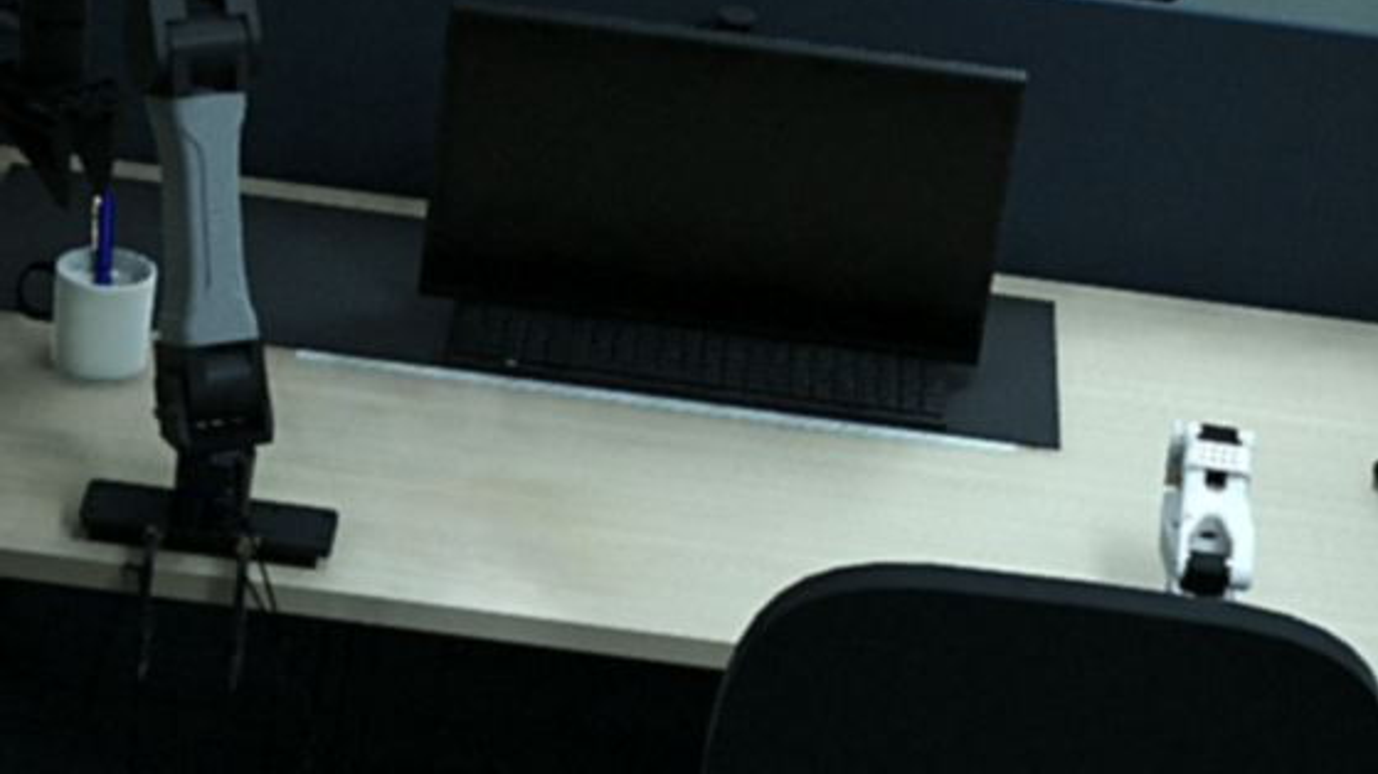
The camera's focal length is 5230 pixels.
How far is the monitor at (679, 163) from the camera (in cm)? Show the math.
True size ~ 49.3 cm
Edge pixels: (436, 132), (1005, 205)
Apparent size = sqrt((1005 - 436)**2 + (205 - 132)**2) = 574 px
Depth = focal length * true size / apparent size = 5230 * 49.3 / 574 = 449.2 cm
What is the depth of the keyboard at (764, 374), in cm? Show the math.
True size ~ 43.3 cm
Edge pixels: (449, 333), (946, 398)
Apparent size = sqrt((946 - 449)**2 + (398 - 333)**2) = 501 px
Depth = focal length * true size / apparent size = 5230 * 43.3 / 501 = 452.0 cm
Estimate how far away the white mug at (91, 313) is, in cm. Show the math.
True size ~ 11.6 cm
Edge pixels: (17, 307), (150, 318)
Apparent size = sqrt((150 - 17)**2 + (318 - 307)**2) = 133 px
Depth = focal length * true size / apparent size = 5230 * 11.6 / 133 = 456.2 cm
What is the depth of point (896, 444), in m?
4.465
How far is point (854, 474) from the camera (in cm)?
440.0
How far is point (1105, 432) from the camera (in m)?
4.544
